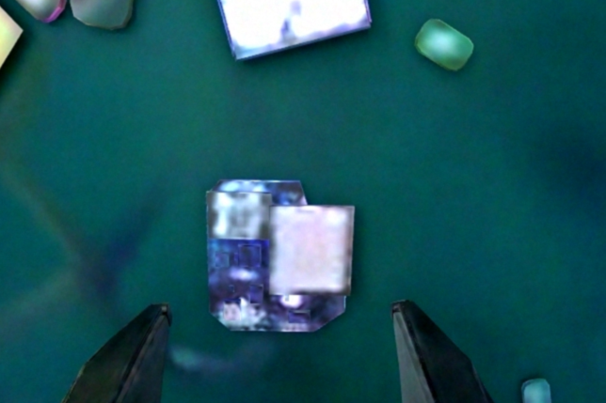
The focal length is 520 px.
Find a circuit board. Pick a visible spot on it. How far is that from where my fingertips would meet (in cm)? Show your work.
Where the fingertips would meet: pixel (281, 307), depth ≈ 9.8 cm
Circuit board: pixel (252, 240), depth ≈ 11.1 cm
Ahead = object depth - fingertip depth = 11.1 - 9.8 = 1.3 cm
Right of the fingertips ≈ -0.7 cm
Down from the fingertips ≈ -1.2 cm
Distance = √(ahead² + right² + down²) = √(1.3² + (-0.7)² + (-1.2)²) = 1.9 cm
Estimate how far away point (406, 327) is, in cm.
8.8
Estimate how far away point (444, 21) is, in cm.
10.1
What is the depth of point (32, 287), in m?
0.117
